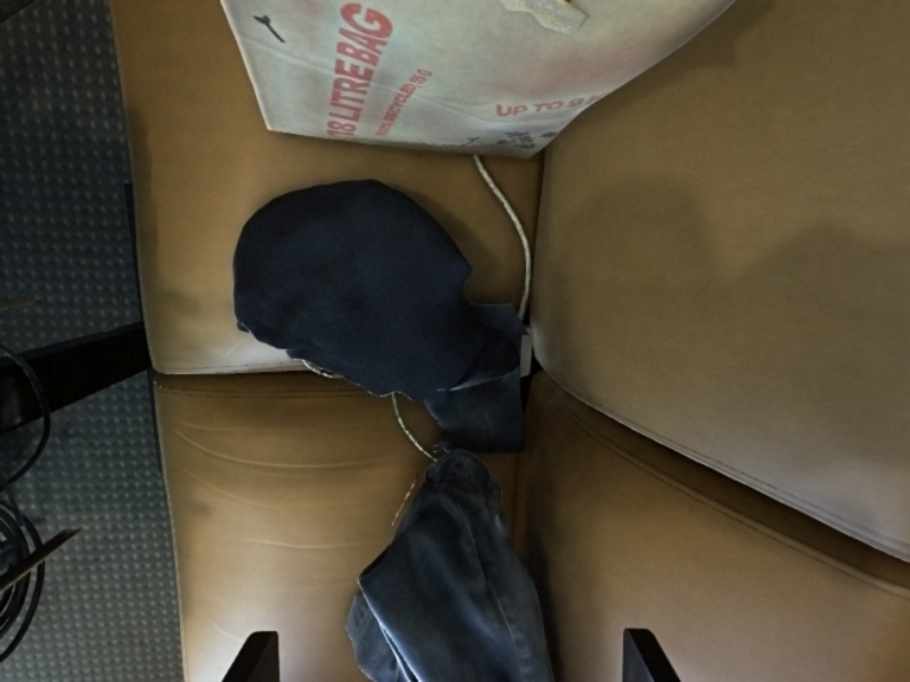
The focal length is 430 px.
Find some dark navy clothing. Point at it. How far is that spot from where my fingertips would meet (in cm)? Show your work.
Where the fingertips would meet: pixel (451, 625), depth ~ 12.4 cm
Dark navy clothing: pixel (372, 256), depth ~ 46.2 cm
Ahead = object depth - fingertip depth = 46.2 - 12.4 = 33.8 cm
Right of the fingertips ~ -8.6 cm
Down from the fingertips ~ -17.1 cm
Straight-line distance = sqrt(ahead**2 + right**2 + down**2) = sqrt(33.8**2 + (-8.6)**2 + (-17.1)**2) = 38.8 cm
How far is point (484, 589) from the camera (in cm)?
45.3
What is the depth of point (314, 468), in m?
0.570
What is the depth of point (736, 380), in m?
0.302
